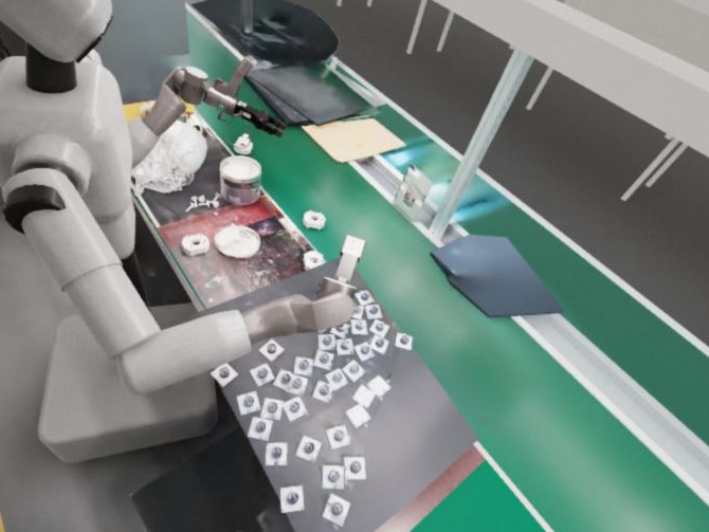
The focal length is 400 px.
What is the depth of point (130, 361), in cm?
59.0
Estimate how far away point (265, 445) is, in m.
0.81
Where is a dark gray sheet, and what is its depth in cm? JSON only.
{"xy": [395, 471], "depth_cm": 83.5}
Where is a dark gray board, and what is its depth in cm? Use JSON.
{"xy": [304, 83], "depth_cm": 194.7}
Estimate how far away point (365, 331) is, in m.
1.04
